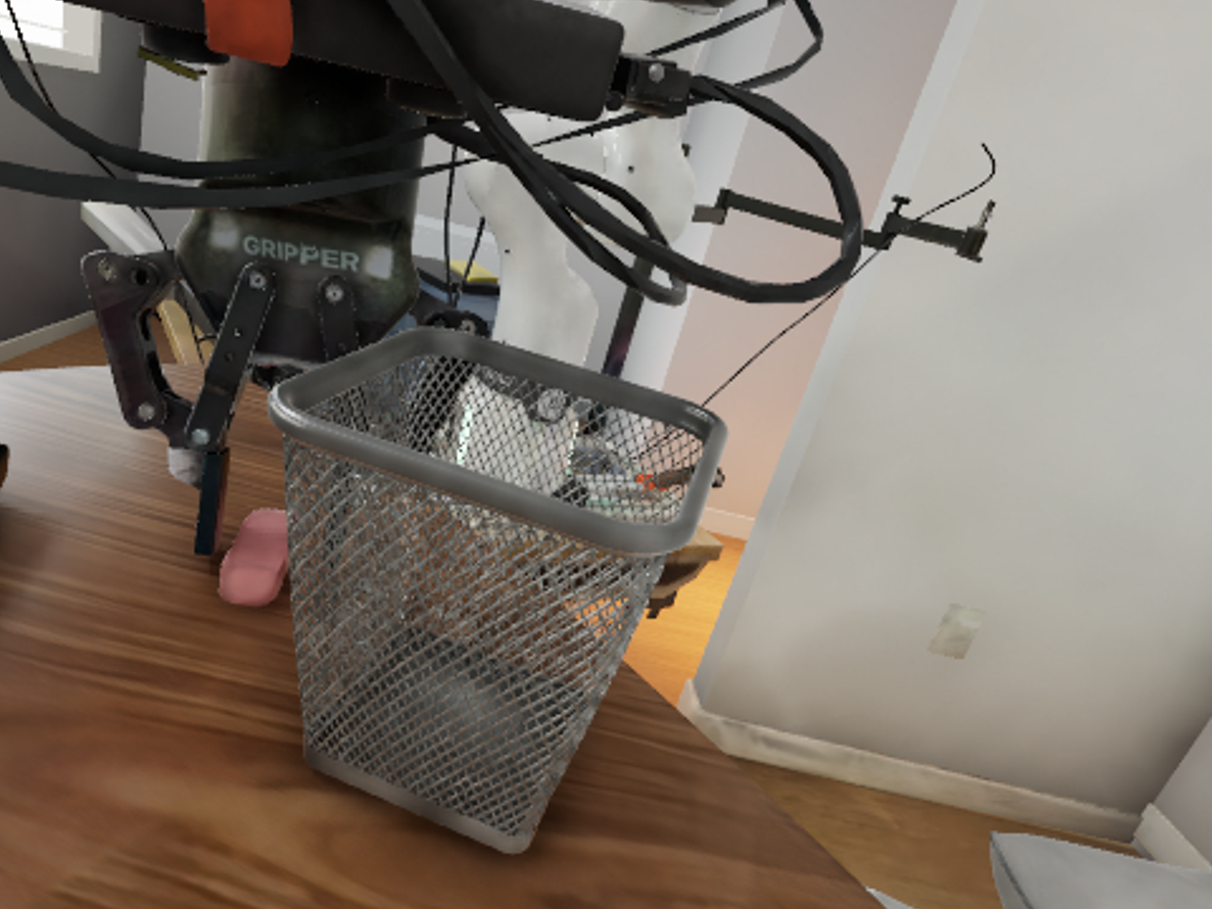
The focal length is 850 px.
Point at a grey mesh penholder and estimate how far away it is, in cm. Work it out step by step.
Position in the image: (506, 725)
Opposite edges: (341, 779), (532, 351)
Size in the image = sqrt((532 - 341)^2 + (779 - 351)^2) = 469 px
Real size ≈ 13.5 cm
Distance from the camera = focal length * real size / size in the image = 850 * 13.5 / 469 = 24.5 cm
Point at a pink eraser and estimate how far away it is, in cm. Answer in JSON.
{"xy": [266, 571], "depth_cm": 30.3}
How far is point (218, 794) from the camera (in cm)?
22.5
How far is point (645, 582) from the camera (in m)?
0.177
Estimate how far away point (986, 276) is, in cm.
157.8
